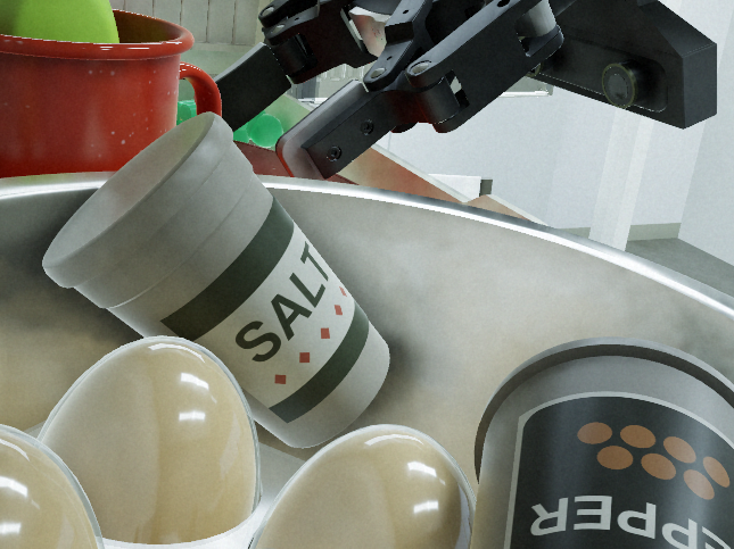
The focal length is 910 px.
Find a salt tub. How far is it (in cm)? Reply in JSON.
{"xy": [197, 254], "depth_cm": 15.6}
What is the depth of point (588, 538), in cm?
10.8
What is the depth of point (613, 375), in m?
0.136
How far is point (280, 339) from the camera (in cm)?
16.7
